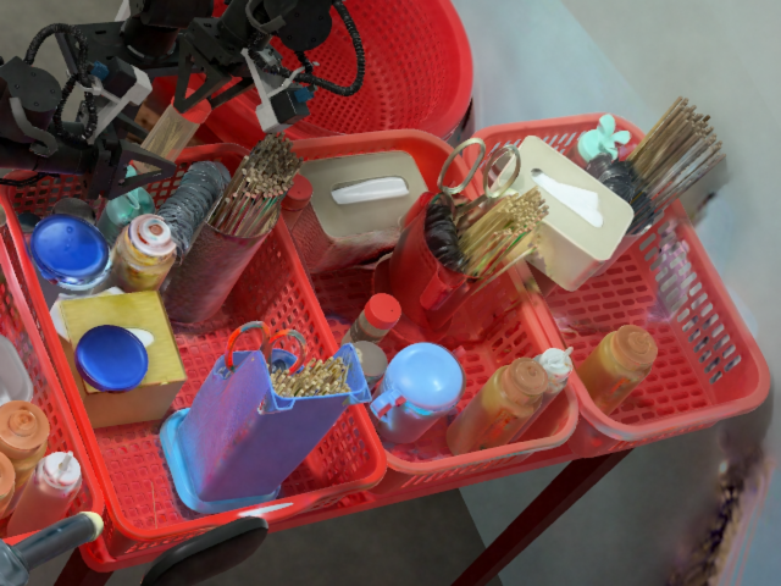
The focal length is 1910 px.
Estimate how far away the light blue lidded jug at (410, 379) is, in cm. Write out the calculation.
Physical span: about 8.9 cm
Edges: (391, 360), (445, 414)
Apparent span = sqrt((445 - 391)^2 + (414 - 360)^2) = 76 px
Distance = focal length * physical span / apparent span = 1910 * 8.9 / 76 = 223.7 cm
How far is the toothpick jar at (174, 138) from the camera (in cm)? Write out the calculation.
Physical span: about 4.0 cm
Edges: (155, 124), (185, 146)
Apparent span = sqrt((185 - 155)^2 + (146 - 124)^2) = 37 px
Distance = focal length * physical span / apparent span = 1910 * 4.0 / 37 = 206.5 cm
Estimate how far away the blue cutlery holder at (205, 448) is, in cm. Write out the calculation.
Physical span: about 14.3 cm
Edges: (212, 369), (304, 458)
Apparent span = sqrt((304 - 212)^2 + (458 - 369)^2) = 128 px
Distance = focal length * physical span / apparent span = 1910 * 14.3 / 128 = 213.4 cm
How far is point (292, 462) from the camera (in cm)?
210.4
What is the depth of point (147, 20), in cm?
229.6
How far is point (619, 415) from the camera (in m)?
2.474
